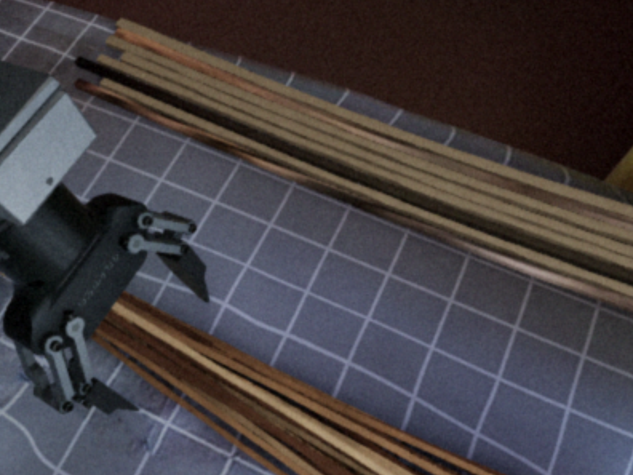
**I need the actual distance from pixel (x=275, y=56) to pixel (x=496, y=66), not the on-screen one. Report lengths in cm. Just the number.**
55

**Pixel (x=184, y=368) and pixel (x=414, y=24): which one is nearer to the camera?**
pixel (x=184, y=368)

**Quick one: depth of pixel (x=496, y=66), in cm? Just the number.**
151

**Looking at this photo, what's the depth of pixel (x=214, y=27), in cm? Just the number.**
155

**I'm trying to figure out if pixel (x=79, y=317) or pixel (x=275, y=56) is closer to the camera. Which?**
pixel (x=79, y=317)

